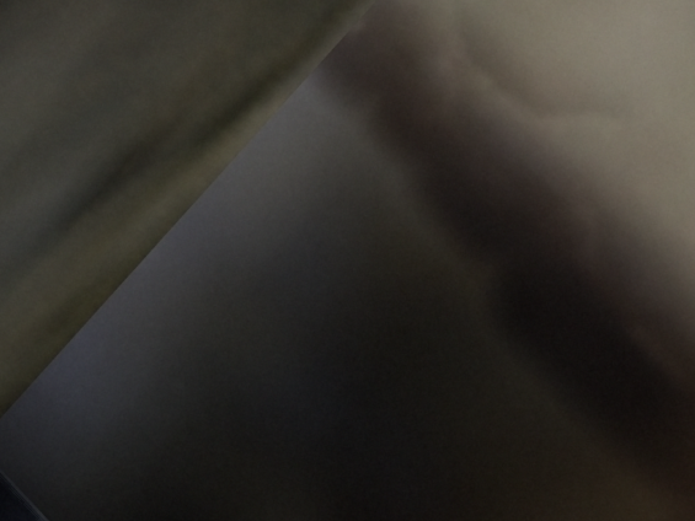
Quick one: depth of the point at (260,254) (centimeters)? No need to be exact. Just the number.

118

Need depth of the point at (143,112) from the camera. I need it in centimeters. No need to be exact. Just the number.

81

Along the viewing direction, how far away is the point at (453,80) (centimeters)? No need to be exact. Just the number.

107

Under 250 centimetres from the camera, the point at (359,454)?

yes

How far is the point at (415,339) from me, looking through this camera (centimeters)? No need to be exact. Just the number.

114

